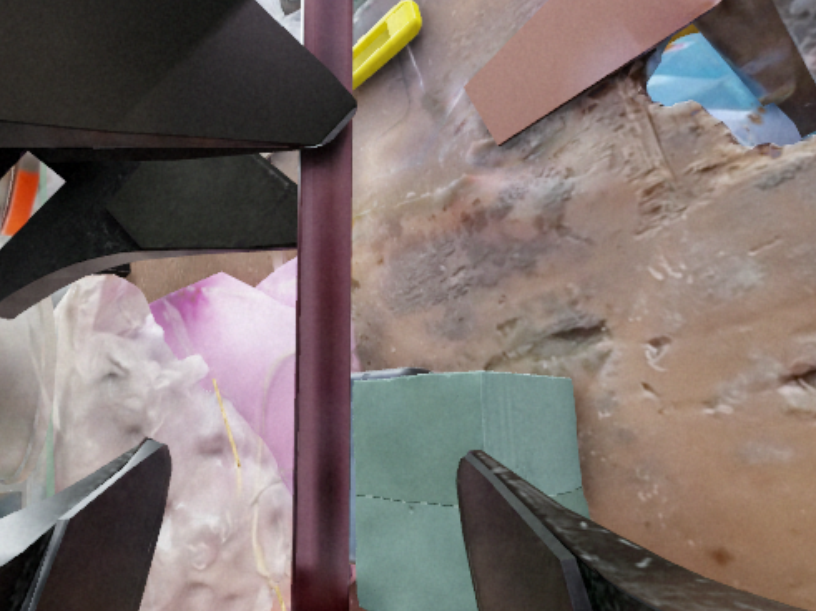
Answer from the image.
distance from fingertips to the yellow plastic handle at (406, 29)	12.9in
camera-to-flat pinkish-brown card at (585, 34) distance	11.9in
fingertip-to-flat pinkish-brown card at (585, 34) lateral offset	Right by 5.2in
